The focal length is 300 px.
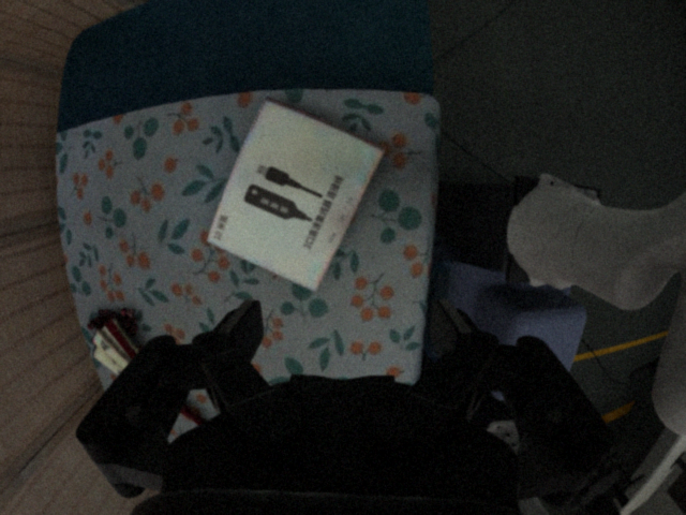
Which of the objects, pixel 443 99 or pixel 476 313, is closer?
pixel 476 313

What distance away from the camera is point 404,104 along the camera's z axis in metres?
0.373

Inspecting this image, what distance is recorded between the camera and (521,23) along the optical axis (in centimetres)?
91.4

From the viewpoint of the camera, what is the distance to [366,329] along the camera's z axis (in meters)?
0.455

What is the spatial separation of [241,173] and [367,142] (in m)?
0.161

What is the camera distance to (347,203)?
36.0cm

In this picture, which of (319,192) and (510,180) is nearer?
(319,192)

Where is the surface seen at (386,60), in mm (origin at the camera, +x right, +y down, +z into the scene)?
(62, -281, 357)

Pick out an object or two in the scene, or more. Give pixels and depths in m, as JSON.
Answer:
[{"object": "white cardboard box", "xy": [281, 184], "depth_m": 0.354}]

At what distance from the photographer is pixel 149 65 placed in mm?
348

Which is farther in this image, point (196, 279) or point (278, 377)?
point (278, 377)

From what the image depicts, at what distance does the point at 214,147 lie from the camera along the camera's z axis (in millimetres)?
386

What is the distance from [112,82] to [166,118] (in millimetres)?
168

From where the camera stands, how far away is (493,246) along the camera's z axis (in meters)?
0.462

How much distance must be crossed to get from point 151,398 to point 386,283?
38.5 centimetres

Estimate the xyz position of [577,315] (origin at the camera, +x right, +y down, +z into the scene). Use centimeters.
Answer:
(46.0, 11.5, 44.8)

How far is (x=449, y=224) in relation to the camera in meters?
0.682

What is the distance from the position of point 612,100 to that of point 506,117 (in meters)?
0.820
